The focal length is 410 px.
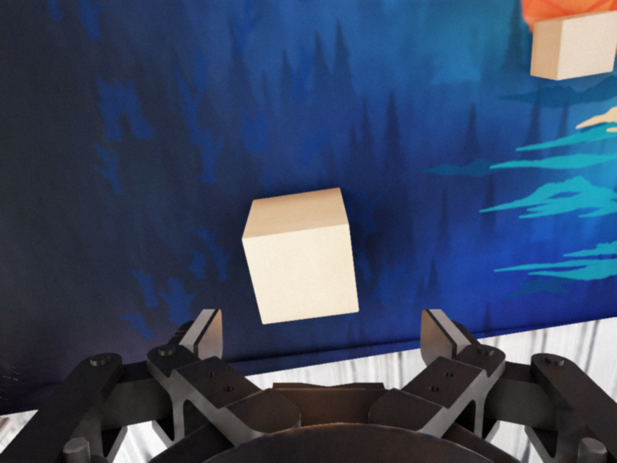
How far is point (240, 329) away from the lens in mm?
329

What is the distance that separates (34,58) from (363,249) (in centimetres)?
23.8

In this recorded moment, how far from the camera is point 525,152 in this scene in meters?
0.270

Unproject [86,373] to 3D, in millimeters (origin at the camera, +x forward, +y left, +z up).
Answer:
(118, 63, -40)

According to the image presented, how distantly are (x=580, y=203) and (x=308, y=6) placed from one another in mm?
223

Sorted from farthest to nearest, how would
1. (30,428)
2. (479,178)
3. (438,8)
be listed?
(479,178) → (438,8) → (30,428)

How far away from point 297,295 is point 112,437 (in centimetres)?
13.6

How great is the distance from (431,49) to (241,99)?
0.116m

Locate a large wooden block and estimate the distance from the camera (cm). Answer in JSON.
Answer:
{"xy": [306, 264], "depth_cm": 23.5}

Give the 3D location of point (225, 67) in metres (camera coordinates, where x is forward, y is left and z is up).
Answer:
(0.245, 0.049, 0.097)

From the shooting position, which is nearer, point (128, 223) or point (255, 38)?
point (255, 38)

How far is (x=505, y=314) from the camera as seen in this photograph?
32.6 centimetres

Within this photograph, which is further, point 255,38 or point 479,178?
point 479,178

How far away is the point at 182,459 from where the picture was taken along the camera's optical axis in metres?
0.085

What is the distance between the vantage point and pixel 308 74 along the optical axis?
0.247m

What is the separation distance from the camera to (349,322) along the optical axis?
0.327 metres

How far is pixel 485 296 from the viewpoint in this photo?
0.319 meters

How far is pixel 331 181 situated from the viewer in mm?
277
